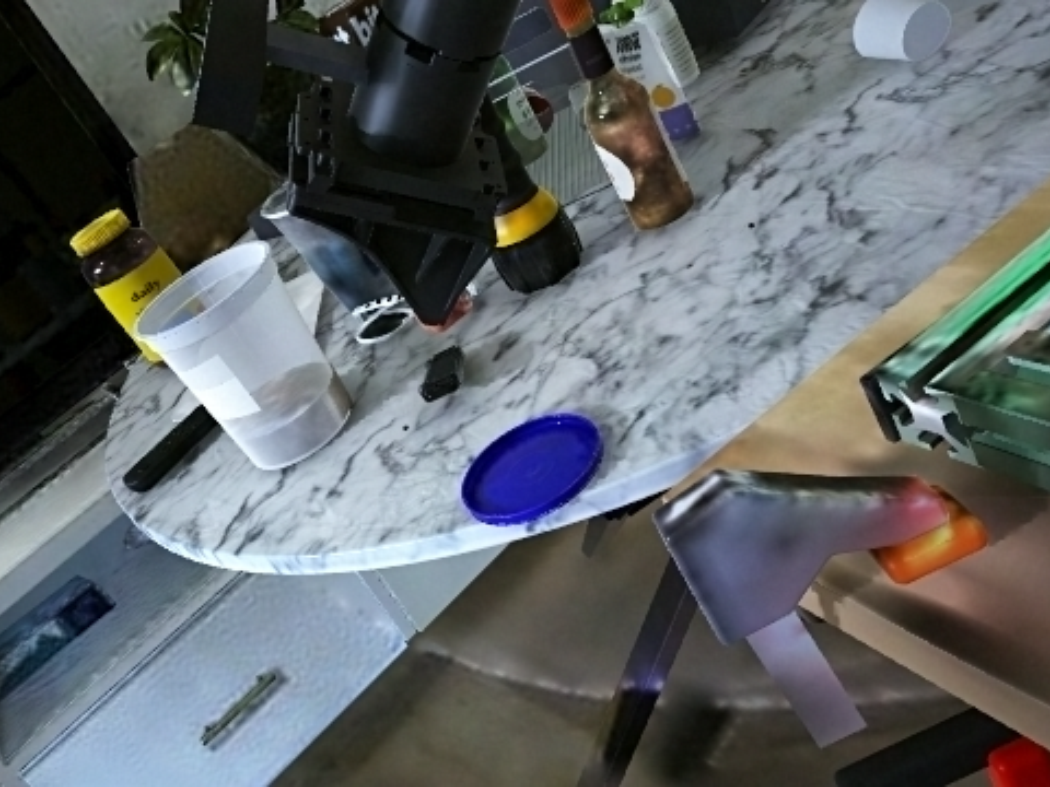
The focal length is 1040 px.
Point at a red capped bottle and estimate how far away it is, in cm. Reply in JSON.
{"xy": [657, 178], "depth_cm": 74.5}
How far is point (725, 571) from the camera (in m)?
0.327
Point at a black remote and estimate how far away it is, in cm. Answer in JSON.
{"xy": [189, 429], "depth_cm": 88.2}
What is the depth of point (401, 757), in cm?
152.5
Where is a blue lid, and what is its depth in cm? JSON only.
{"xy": [554, 457], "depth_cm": 59.5}
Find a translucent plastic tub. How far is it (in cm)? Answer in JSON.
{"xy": [292, 405], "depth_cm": 74.1}
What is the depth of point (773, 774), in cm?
119.7
